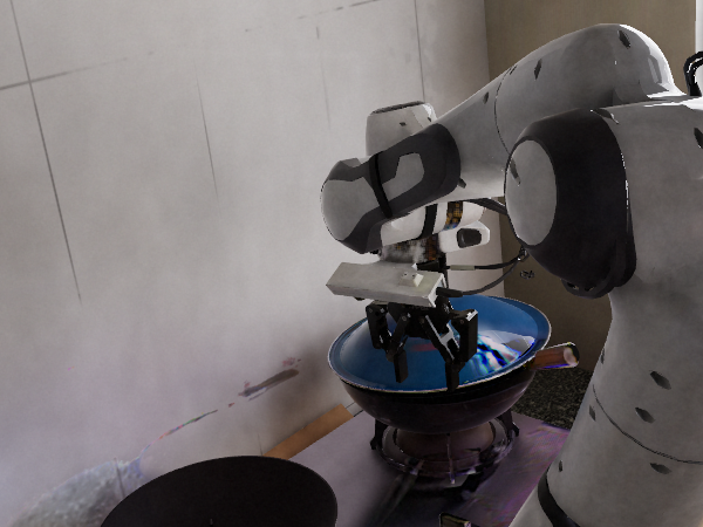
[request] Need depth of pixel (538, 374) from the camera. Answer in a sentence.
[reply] It's 1.81 meters away.
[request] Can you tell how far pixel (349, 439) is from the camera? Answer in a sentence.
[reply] It's roughly 1.50 meters from the lens.
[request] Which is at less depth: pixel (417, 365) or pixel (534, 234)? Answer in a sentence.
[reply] That's pixel (534, 234).
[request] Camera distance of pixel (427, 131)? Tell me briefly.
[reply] About 0.80 meters from the camera.
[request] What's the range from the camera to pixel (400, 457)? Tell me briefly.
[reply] About 1.41 meters.
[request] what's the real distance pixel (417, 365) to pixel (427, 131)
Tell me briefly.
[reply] Roughly 0.56 meters.
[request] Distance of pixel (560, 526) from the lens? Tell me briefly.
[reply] 0.67 meters from the camera.
